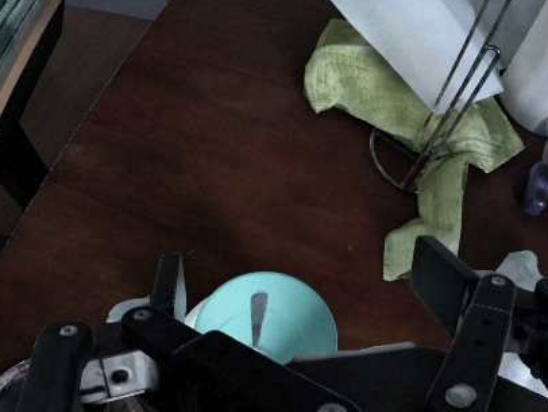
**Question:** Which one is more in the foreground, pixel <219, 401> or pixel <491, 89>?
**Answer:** pixel <219, 401>

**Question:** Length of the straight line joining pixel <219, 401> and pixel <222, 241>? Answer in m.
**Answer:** 0.377 meters

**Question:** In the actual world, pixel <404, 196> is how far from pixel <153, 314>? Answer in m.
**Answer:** 0.446 meters

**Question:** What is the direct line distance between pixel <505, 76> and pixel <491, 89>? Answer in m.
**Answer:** 0.079 meters

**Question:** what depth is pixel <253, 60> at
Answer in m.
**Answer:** 0.593 meters

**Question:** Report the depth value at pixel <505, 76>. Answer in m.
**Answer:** 0.590 meters

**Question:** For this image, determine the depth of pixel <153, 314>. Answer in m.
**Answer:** 0.109 meters

